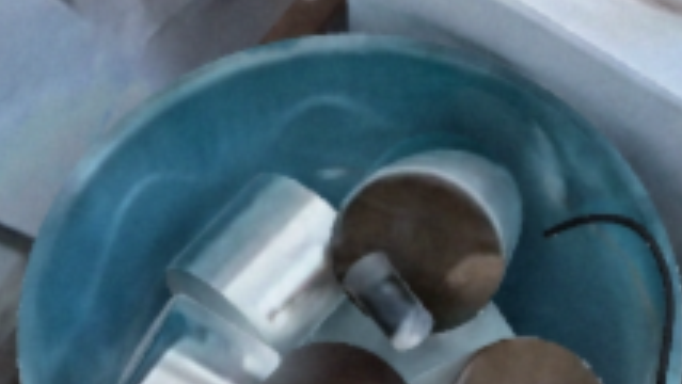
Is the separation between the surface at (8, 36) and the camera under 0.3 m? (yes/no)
No

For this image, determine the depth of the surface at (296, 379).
0.332 m

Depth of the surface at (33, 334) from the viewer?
0.338 m

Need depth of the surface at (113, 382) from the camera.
0.358 m

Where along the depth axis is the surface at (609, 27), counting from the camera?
0.350 m

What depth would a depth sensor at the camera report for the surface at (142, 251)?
0.372 m

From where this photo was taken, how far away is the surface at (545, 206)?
0.387 m

